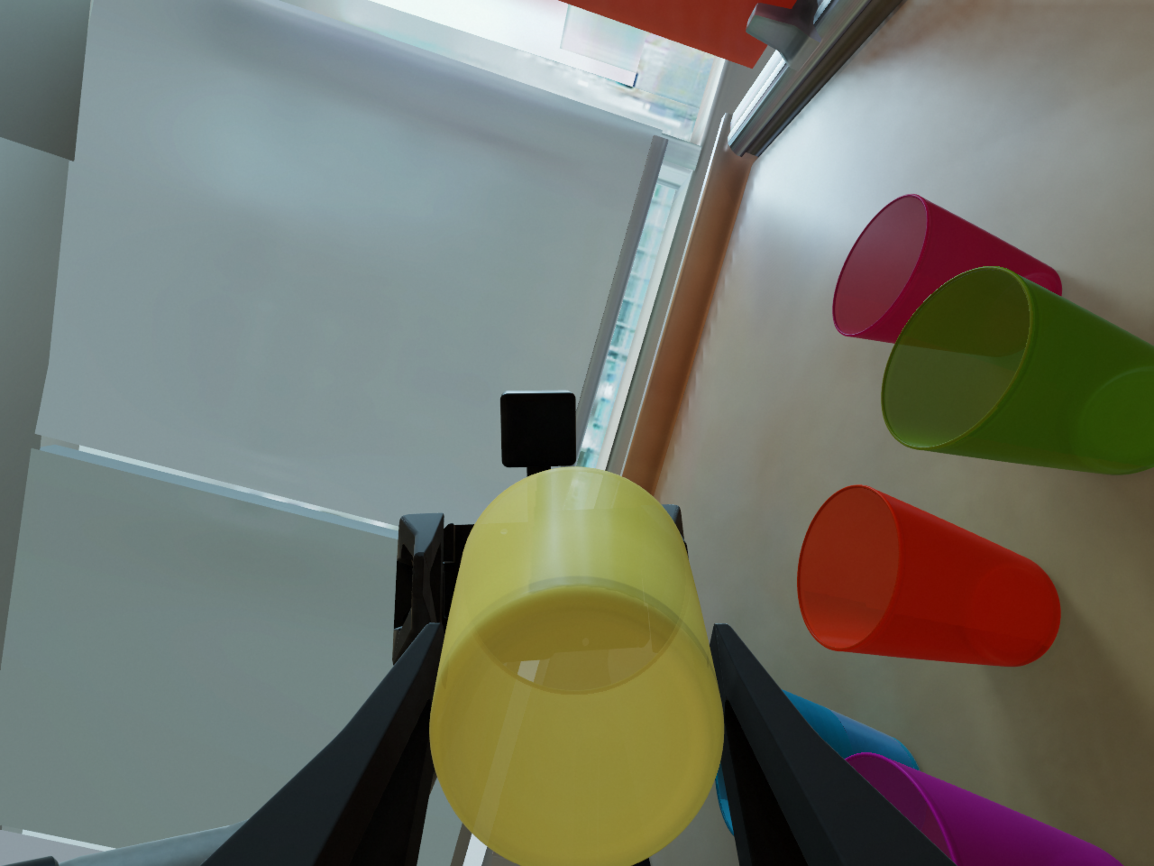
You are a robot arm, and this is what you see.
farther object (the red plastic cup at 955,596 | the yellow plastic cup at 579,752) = the red plastic cup
